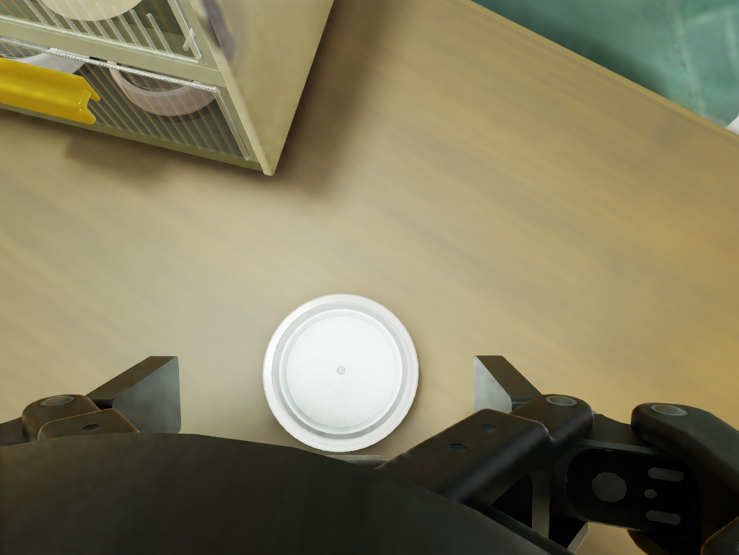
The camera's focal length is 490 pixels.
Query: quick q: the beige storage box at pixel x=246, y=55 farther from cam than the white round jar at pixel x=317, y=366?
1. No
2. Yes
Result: 1. No
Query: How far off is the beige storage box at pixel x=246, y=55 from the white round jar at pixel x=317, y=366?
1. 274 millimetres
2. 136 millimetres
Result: 2. 136 millimetres
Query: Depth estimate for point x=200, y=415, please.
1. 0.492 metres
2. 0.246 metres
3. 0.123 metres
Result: 2. 0.246 metres
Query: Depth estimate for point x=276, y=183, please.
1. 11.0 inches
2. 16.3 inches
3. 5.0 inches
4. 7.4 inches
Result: 1. 11.0 inches
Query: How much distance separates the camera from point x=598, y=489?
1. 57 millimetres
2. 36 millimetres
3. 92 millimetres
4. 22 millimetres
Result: 3. 92 millimetres
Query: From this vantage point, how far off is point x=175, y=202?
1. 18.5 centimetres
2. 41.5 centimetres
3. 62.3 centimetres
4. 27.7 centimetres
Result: 4. 27.7 centimetres
